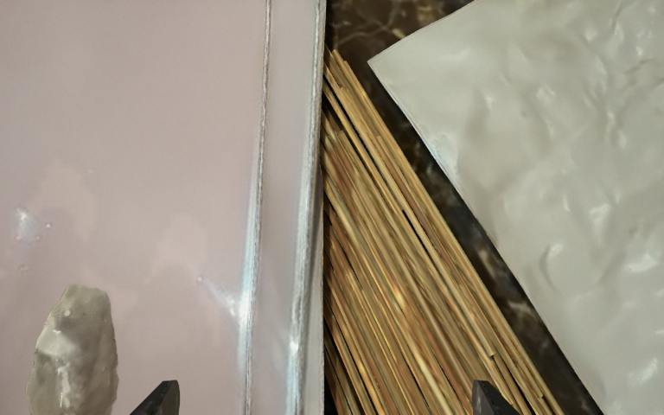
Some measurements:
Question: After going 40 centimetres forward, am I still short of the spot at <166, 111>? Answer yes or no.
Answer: no

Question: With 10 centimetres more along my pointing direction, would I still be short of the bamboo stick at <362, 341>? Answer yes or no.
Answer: yes

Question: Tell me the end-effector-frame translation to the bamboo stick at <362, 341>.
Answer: right 1.5 centimetres, down 9.1 centimetres, forward 14.8 centimetres

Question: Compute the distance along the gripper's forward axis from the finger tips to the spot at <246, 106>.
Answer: 19.8 centimetres

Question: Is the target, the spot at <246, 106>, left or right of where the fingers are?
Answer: left

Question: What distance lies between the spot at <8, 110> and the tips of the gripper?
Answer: 25.0 centimetres

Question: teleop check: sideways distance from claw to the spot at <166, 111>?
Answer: left 7.8 centimetres

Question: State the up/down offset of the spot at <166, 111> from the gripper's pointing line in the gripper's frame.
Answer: up 0.5 centimetres

